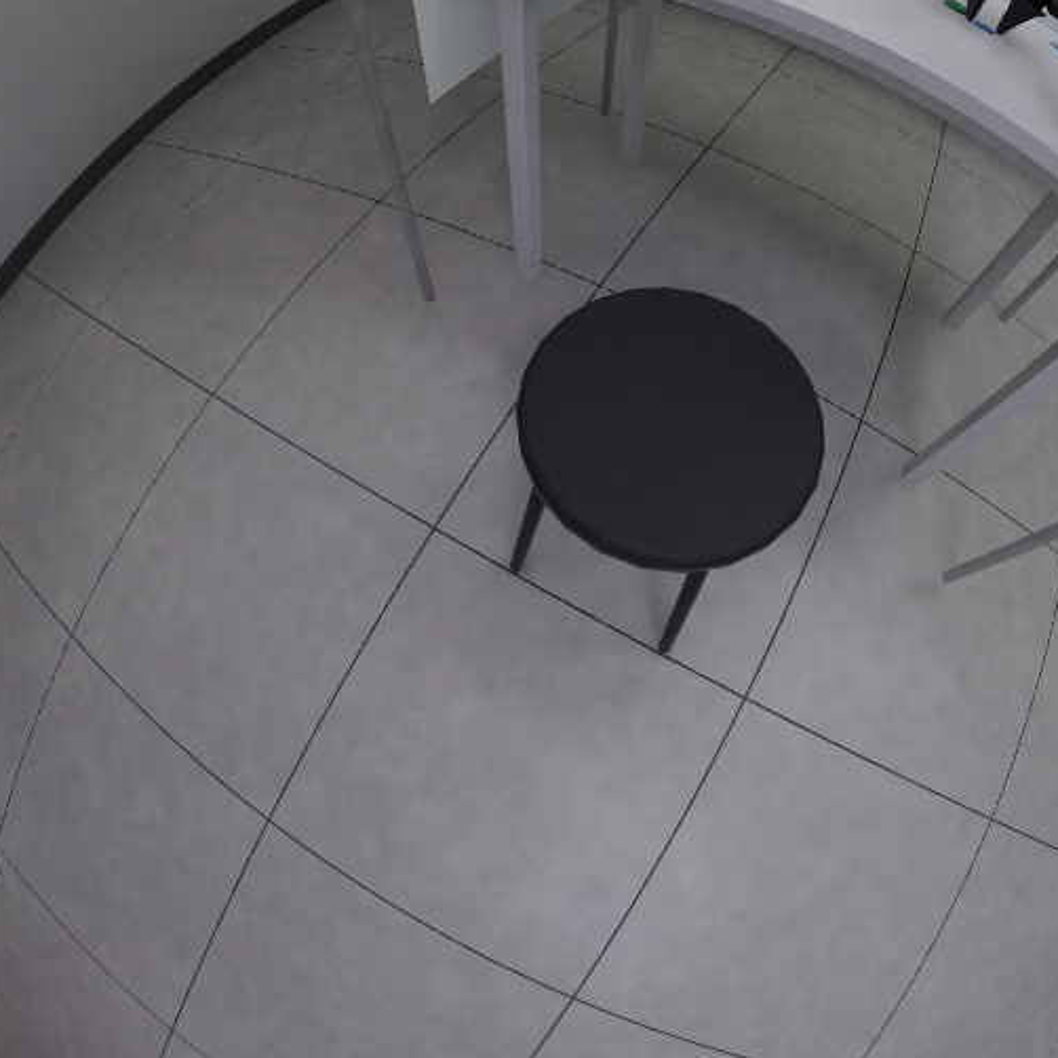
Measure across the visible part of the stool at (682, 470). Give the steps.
True span ≈ 29.5 cm
Opposite edges: (520, 381), (788, 528)
Span in the image = √((788 - 520)² + (528 - 381)²) = 306 px
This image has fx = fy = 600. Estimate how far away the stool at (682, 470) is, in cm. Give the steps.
Depth = focal length · true span / span in the image = 600 · 29.5 / 306 = 57.8 cm
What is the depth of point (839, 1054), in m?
0.762
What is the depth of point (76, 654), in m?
0.889
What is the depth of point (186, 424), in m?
1.034
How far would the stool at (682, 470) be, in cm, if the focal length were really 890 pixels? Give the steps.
Depth = focal length · true span / span in the image = 890 · 29.5 / 306 = 85.8 cm
